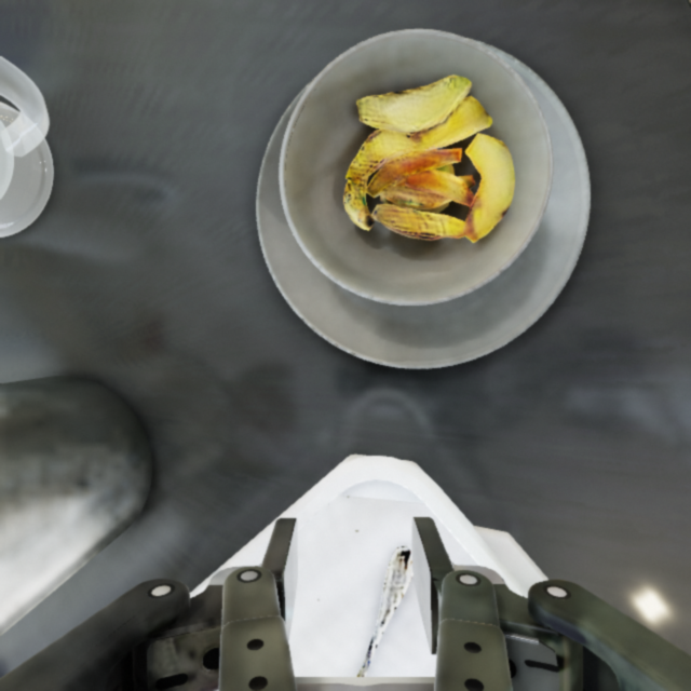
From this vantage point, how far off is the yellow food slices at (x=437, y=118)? Approx. 26.5 cm
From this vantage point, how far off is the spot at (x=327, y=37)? Approx. 31.3 cm
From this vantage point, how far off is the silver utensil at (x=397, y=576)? Approx. 32.1 cm
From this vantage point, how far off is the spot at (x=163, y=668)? Approx. 10.0 cm
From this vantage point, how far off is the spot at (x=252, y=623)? Approx. 8.8 cm
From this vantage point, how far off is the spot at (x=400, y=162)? Approx. 28.0 cm
